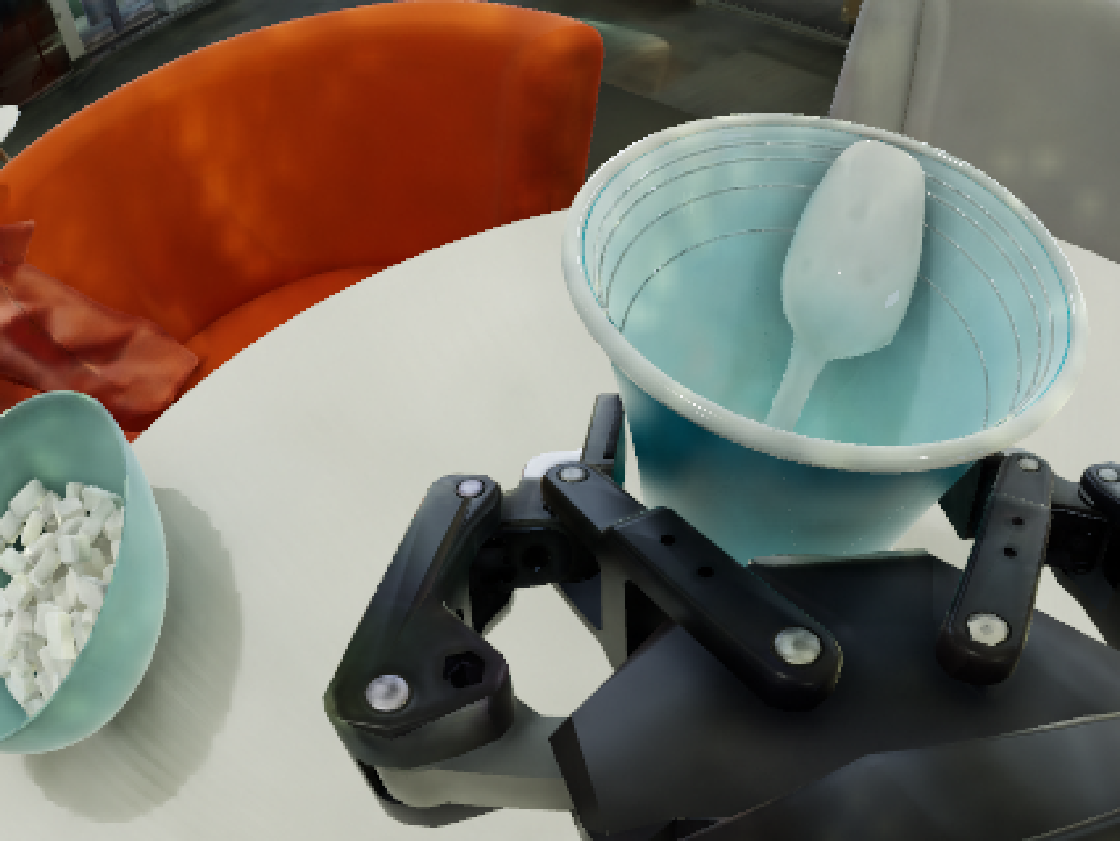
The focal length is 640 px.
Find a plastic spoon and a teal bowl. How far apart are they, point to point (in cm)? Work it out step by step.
Plastic spoon: pixel (878, 209), depth ~ 13.2 cm
Teal bowl: pixel (77, 433), depth ~ 23.1 cm
Offset across the image ~ 34.4 cm
Depth offset = 23.1 - 13.2 = 9.9 cm
Total distance = sqrt(offset across the image**2 + depth offset**2) = sqrt(34.4**2 + 9.9**2) = 35.8 cm
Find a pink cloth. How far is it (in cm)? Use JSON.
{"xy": [46, 338], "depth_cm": 49.8}
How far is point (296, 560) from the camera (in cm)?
24.2
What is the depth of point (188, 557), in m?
0.237
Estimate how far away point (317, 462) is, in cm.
27.6
